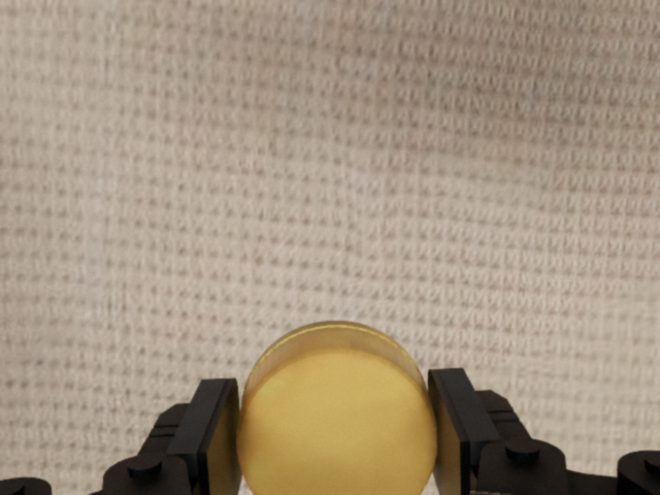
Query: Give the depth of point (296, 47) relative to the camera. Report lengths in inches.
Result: Roughly 15.2 inches.
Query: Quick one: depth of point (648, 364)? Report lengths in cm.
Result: Roughly 41.9 centimeters.
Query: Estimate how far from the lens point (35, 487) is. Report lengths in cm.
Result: Roughly 10.8 centimeters.
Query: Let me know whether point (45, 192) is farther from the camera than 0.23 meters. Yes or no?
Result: Yes.
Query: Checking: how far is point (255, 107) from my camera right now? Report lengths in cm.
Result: Roughly 39.0 centimeters.
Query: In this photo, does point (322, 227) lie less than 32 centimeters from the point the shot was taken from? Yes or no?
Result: No.
